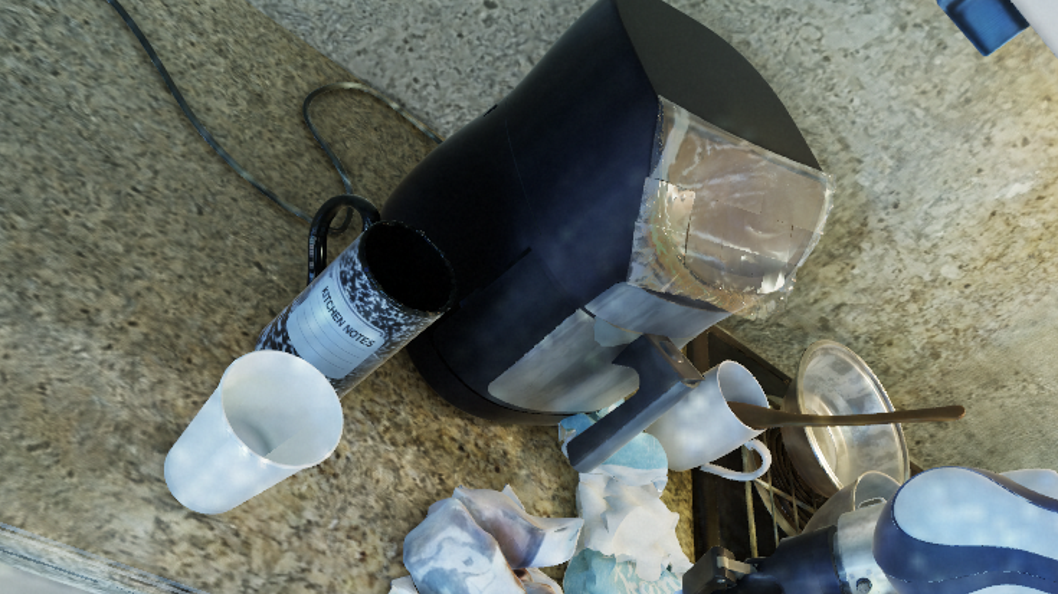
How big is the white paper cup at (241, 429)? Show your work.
Real size: about 12.6 cm
Opposite edges: (164, 470), (329, 383)
Size in the image = sqrt((329 - 164)^2 + (470 - 383)^2) = 187 px
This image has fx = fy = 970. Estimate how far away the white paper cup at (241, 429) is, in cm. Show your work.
Depth = focal length * real size / size in the image = 970 * 12.6 / 187 = 65.4 cm
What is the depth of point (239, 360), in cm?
64.2
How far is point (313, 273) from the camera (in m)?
0.788
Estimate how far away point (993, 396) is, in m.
1.491
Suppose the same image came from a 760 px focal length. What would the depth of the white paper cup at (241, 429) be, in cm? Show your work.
Depth = focal length * real size / size in the image = 760 * 12.6 / 187 = 51.2 cm
